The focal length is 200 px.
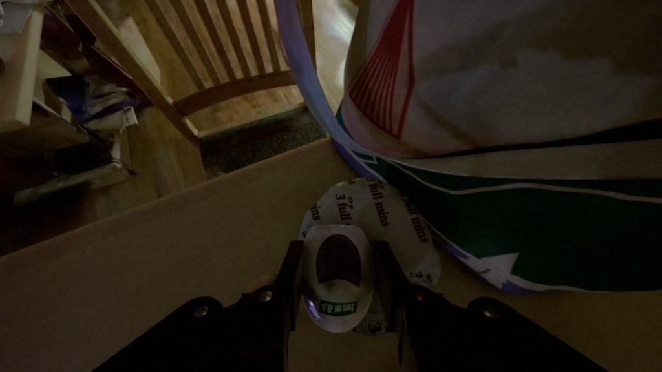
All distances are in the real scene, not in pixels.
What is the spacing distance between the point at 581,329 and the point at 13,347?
0.515 metres

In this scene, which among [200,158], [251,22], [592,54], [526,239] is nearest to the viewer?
[592,54]

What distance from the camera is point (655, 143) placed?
69 millimetres

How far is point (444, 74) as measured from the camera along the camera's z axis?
10.6cm

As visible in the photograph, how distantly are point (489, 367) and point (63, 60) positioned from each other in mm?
2057

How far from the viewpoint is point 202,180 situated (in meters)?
1.072

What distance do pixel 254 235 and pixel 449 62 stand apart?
0.218 metres

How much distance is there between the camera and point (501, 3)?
7.9 cm

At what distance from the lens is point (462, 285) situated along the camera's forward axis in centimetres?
20.9

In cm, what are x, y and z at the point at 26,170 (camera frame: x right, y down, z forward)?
(-132.9, -6.6, 87.8)

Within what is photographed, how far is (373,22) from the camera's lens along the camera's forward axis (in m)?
0.120

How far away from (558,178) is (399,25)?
100 mm

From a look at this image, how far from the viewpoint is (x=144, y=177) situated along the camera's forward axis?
1061 millimetres

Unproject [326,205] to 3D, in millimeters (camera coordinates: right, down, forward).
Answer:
(-4, 15, 148)

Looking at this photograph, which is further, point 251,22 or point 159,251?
point 251,22

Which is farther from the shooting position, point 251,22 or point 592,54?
point 251,22

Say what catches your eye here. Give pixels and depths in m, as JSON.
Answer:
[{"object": "chair", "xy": [271, 127], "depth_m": 0.678}, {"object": "white egg-shaped container", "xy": [324, 292], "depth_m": 0.095}]

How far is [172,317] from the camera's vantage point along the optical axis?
0.192ft
